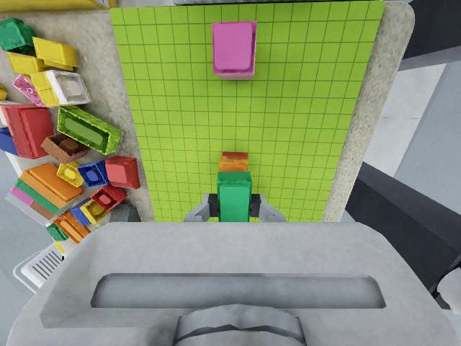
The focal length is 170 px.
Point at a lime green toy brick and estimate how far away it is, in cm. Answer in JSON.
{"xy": [82, 131], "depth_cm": 20.4}
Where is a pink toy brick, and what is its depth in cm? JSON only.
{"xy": [230, 34], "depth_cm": 11.7}
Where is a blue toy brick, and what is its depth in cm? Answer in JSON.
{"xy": [95, 169], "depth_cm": 23.1}
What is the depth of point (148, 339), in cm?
6.1
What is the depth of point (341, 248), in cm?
10.3
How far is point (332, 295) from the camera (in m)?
0.083
